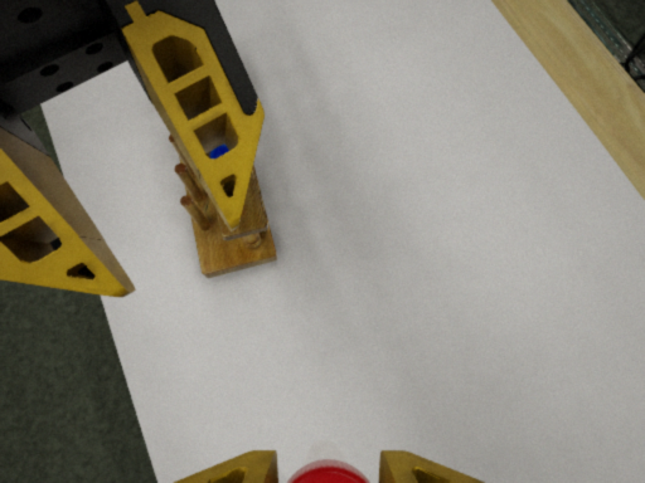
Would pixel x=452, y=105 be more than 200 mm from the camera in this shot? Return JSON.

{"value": true}

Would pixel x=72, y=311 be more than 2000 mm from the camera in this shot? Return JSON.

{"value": false}

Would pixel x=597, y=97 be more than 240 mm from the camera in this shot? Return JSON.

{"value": true}

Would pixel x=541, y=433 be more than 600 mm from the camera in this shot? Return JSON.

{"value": false}

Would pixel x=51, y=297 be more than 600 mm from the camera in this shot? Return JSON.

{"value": true}

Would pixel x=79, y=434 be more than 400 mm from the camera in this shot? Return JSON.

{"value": true}

